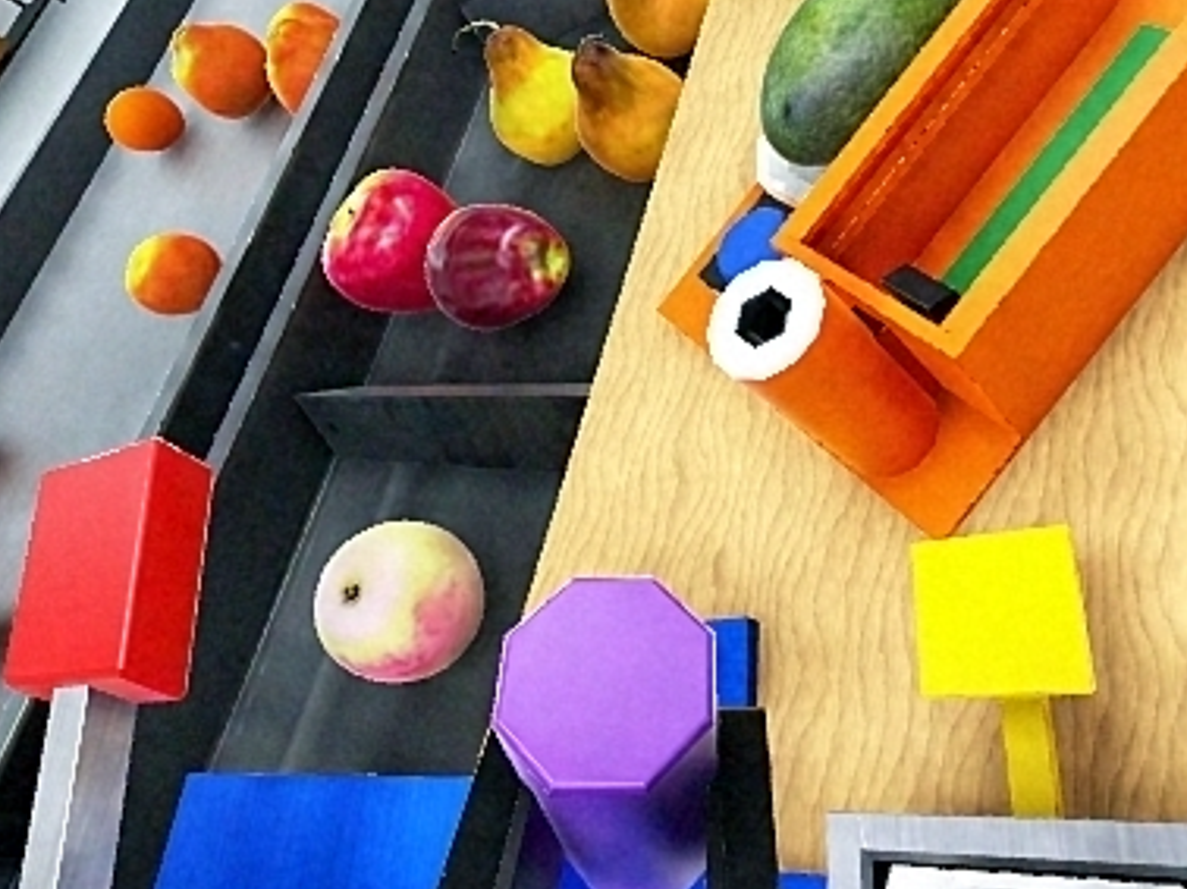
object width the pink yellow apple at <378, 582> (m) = 0.081
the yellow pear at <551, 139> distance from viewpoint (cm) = 59.7
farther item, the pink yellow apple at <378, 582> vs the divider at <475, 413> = divider
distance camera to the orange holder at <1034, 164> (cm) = 30.9
